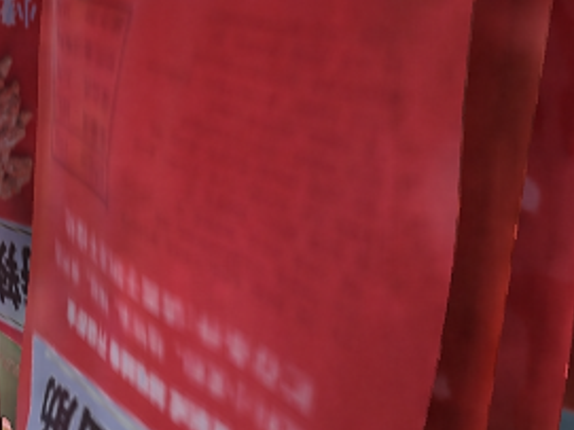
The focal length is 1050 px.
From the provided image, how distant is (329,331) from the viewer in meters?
0.197

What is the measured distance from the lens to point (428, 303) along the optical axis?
18.4 cm

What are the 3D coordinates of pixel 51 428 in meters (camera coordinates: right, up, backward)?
(-0.067, -0.061, -0.292)

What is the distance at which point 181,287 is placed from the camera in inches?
8.95

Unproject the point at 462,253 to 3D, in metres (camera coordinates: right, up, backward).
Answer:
(0.031, -0.007, -0.190)

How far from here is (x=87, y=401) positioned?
0.271 m

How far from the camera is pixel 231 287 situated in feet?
0.705

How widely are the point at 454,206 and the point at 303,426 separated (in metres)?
0.055

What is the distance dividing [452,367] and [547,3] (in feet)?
0.216

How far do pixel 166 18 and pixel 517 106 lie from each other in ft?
0.295

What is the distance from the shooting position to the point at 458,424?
19.4cm

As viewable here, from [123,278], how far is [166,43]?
5.6cm

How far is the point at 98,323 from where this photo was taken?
0.873 ft

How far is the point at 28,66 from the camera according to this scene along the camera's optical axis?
1.217 feet

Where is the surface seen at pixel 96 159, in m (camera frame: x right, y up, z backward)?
(-0.048, 0.014, -0.262)

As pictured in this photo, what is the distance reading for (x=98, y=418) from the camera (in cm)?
26.5
